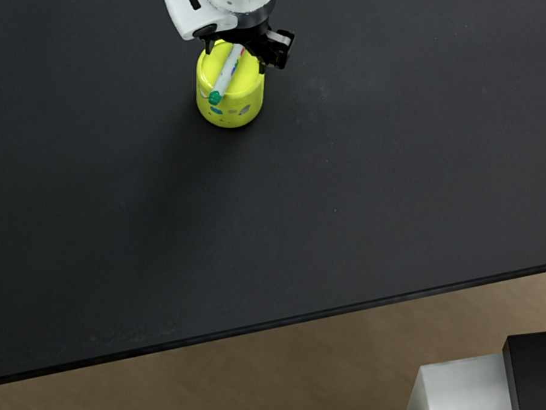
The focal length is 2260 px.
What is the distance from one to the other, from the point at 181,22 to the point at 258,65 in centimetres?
23.2

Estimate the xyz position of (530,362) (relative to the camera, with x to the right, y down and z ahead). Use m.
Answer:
(0.339, 0.207, 2.965)

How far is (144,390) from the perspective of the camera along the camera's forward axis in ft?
11.697

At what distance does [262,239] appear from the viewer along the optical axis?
2.876 metres

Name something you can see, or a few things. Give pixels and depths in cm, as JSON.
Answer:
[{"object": "green marker", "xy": [227, 77], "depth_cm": 283.4}]

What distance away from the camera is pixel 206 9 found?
2.644 meters

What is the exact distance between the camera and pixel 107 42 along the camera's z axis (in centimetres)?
296.9

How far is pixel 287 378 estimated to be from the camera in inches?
140.94

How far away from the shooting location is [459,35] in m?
2.988

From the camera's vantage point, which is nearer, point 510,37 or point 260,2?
point 260,2

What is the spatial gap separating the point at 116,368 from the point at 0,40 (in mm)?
783

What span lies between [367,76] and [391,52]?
0.048 m

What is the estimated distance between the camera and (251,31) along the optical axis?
106.28 inches

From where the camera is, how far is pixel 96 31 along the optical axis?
2.974m

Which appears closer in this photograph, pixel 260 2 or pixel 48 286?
pixel 260 2

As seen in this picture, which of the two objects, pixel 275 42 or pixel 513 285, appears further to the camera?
pixel 513 285

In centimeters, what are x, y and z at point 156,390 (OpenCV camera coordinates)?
(-18.4, 29.3, 356.6)

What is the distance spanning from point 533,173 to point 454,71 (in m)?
0.175
